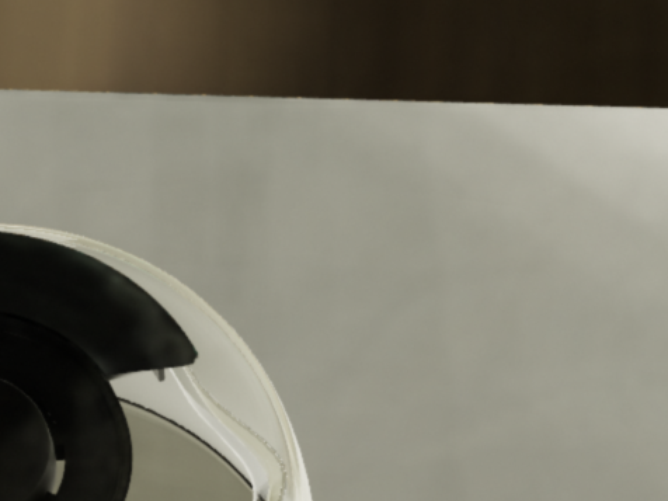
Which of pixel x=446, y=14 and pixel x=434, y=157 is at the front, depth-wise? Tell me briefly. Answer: The nearer to the camera, of pixel x=446, y=14 and pixel x=434, y=157, is pixel x=434, y=157.
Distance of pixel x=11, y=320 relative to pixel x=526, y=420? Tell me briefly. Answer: distance from pixel x=526, y=420 to pixel x=11, y=320 is roughly 14.2 cm
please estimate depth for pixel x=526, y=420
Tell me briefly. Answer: Relative to the camera, pixel x=526, y=420 sits at a depth of 104.9 cm.
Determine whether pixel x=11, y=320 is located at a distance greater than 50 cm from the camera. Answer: Yes.
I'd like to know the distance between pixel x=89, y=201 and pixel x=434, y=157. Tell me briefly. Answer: The distance from pixel x=89, y=201 to pixel x=434, y=157 is 7.3 cm.
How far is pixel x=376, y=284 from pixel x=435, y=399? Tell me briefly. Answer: The direct distance between pixel x=376, y=284 and pixel x=435, y=399 works out to 2.9 cm.
